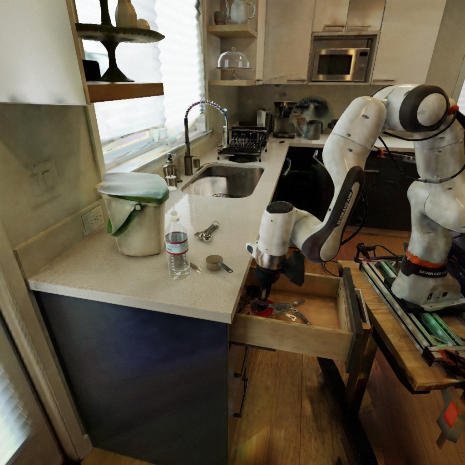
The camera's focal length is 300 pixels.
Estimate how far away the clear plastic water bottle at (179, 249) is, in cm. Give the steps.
Real size ≈ 6.2 cm
Opposite edges: (166, 251), (188, 249)
Size in the image = √((188 - 166)² + (251 - 249)²) = 22 px
Distance = focal length × real size / size in the image = 300 × 6.2 / 22 = 84.5 cm
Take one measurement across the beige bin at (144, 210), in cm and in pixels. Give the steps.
Real size ≈ 30.9 cm
Opposite edges: (133, 172), (133, 256)
Size in the image = 256 - 172 = 84 px
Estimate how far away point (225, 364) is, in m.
0.902
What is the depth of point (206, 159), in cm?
227.9
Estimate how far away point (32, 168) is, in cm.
90.1
